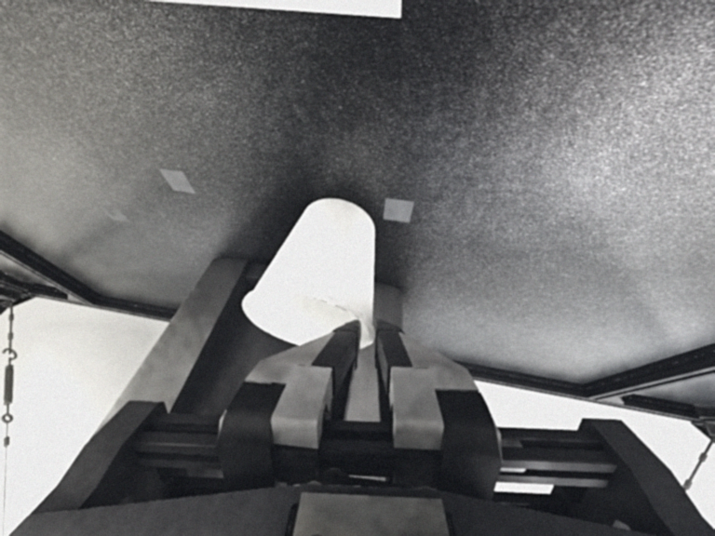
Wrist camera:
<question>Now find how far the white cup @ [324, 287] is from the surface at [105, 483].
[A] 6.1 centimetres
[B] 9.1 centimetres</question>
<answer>B</answer>
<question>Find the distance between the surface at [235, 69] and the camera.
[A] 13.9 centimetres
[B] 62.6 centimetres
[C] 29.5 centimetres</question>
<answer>A</answer>
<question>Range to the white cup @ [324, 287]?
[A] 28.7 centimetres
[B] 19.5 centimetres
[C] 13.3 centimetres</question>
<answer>C</answer>
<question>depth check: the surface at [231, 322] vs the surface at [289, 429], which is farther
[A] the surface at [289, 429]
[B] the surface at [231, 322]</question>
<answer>B</answer>
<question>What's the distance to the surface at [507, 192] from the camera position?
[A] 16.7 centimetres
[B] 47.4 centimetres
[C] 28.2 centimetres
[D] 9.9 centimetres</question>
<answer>A</answer>
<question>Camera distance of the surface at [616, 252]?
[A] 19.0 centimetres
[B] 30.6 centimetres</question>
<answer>A</answer>
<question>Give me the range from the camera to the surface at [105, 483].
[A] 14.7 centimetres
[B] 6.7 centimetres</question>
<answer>B</answer>
